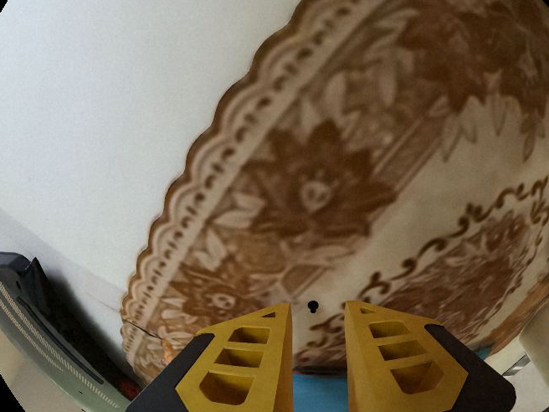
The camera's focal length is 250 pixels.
the spot at <510, 316> left/right from fingers (inches): right: 6.1
remaining fingertip advance to the spot at <333, 216> (inches): 0.3
the spot at <444, 240> along-axis offset from fingertips (inches): 0.5
the spot at <444, 240> left-right relation to gripper: right
up/down move to align with the spot at <444, 240> (tool frame) (inches): up: 0.9
